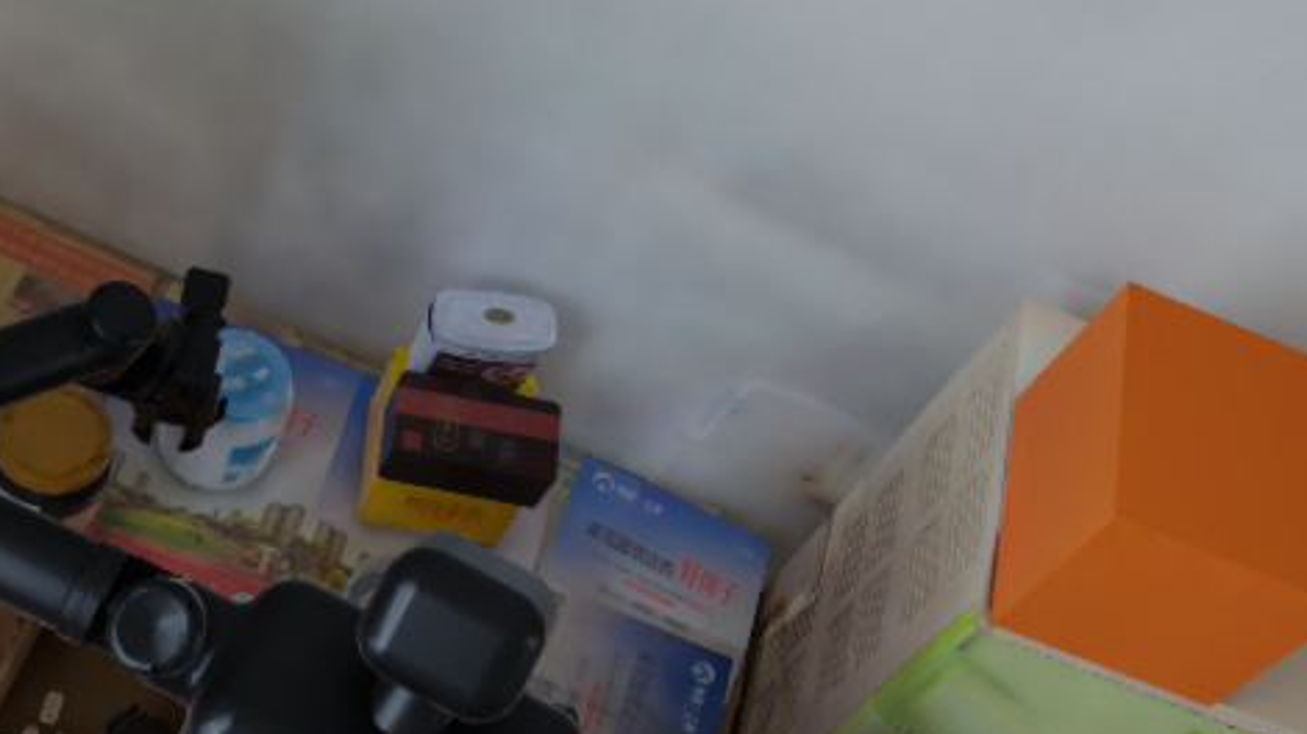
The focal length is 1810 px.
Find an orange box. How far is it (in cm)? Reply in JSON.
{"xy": [1219, 576], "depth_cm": 152.4}
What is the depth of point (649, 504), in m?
2.414
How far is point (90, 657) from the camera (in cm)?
219.8
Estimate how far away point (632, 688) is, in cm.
224.1
